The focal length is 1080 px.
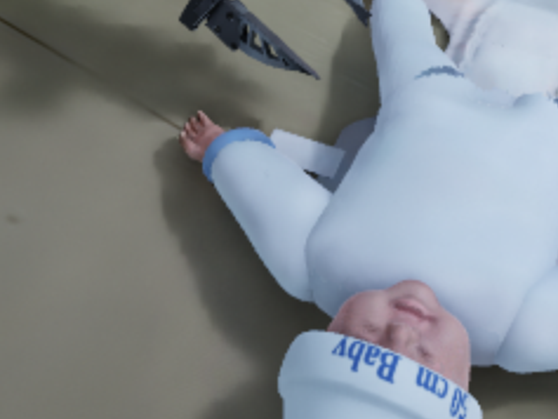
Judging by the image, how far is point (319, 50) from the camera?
3.159 ft

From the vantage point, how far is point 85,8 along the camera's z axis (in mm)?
1010

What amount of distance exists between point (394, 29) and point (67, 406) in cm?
38.8

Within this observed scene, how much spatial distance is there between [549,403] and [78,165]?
0.421 metres

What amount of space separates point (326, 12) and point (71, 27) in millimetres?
233

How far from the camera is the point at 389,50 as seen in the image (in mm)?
864

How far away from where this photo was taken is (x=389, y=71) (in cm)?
84.2

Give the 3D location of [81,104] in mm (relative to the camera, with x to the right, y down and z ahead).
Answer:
(-170, -91, 945)

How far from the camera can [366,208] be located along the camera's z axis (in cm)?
74.7

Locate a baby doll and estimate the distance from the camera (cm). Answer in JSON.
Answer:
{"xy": [394, 417], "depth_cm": 64.8}

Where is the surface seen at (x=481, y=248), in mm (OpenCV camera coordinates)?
(136, 26, 721)

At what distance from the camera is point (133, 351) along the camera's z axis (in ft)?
2.654

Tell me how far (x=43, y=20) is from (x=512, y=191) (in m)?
0.488

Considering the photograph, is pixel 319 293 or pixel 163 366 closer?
pixel 319 293

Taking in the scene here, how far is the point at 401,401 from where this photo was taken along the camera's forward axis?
25.40 inches

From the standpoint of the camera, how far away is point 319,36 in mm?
972
